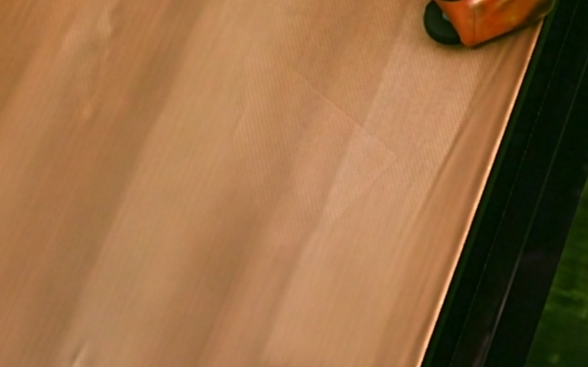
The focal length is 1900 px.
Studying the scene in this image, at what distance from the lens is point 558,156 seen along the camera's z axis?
1.072m

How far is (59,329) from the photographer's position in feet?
2.351

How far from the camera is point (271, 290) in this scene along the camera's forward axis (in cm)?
71.3

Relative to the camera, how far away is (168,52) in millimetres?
761

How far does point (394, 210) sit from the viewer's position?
0.721 meters

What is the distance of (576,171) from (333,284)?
38.6 cm

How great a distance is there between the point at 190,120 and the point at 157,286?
0.229 feet

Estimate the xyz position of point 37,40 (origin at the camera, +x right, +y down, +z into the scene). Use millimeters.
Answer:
(-103, -58, 770)

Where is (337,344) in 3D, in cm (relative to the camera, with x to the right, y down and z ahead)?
(1.6, 5.9, 70.1)

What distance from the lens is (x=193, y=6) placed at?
2.521 ft

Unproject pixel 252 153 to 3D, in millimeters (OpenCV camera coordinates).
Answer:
(-16, -12, 738)

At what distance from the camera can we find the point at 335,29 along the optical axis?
2.482ft

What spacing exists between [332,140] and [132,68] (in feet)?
0.288

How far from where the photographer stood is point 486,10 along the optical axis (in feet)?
2.364

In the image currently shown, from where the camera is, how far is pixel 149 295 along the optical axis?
28.27 inches
